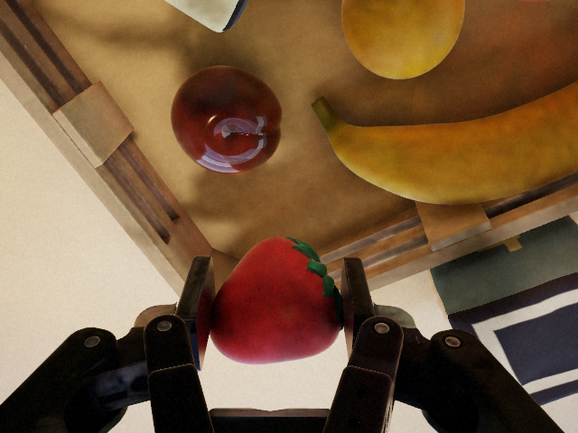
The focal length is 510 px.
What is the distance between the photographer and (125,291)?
0.350m

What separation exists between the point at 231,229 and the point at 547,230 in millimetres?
174

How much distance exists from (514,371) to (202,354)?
170 mm

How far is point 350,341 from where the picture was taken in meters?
0.161

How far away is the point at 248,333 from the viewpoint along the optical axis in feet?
0.557

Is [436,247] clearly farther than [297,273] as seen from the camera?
Yes

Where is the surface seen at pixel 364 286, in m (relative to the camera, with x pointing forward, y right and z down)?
(0.167, 0.025, 0.023)

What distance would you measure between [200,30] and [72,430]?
0.632 feet

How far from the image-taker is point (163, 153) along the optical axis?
0.291 metres

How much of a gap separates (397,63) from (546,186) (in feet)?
0.340

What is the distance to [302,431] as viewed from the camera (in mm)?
115

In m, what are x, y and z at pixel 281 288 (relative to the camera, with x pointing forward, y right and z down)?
(0.167, -0.002, 0.023)

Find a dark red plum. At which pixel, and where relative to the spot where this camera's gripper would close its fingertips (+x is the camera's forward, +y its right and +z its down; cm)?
(243, 138), offset (4.5, -1.7, -5.9)

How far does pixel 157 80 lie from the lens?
0.271 m

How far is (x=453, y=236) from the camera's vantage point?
25.2cm

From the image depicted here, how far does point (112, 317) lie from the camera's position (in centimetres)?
36.2

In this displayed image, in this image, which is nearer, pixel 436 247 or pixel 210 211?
pixel 436 247

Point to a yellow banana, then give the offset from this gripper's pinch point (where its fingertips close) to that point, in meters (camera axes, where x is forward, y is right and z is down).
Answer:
(548,152), offset (0.046, 0.125, -0.052)

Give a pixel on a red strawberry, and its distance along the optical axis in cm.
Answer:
(259, 294), 16.9 cm

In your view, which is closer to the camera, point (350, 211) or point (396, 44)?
point (396, 44)
